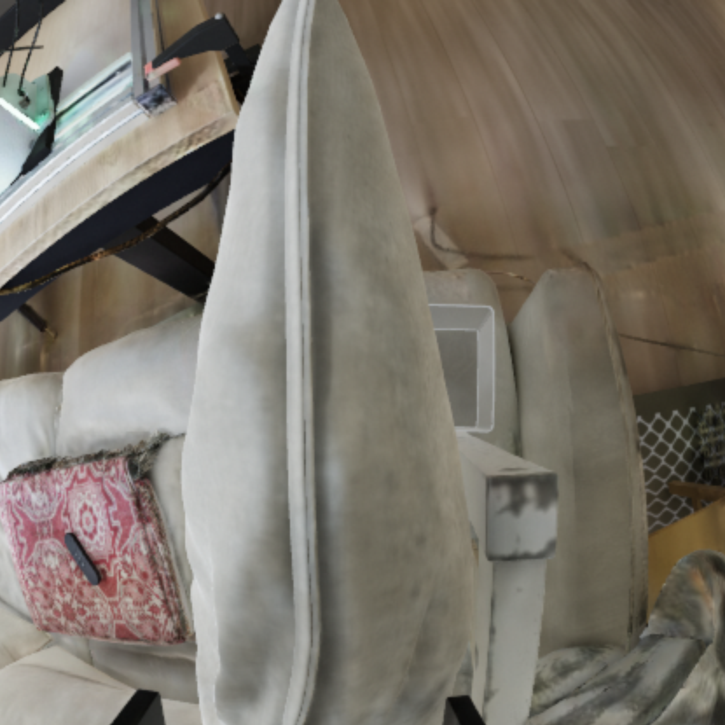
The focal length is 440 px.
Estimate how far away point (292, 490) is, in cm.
10.3
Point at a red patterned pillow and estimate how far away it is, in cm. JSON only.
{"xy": [86, 498], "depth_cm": 69.6}
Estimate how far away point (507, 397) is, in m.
0.63
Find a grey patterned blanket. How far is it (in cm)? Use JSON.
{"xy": [703, 587], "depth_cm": 30.2}
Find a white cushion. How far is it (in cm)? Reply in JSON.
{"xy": [317, 559], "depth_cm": 9.7}
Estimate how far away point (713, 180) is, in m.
0.83
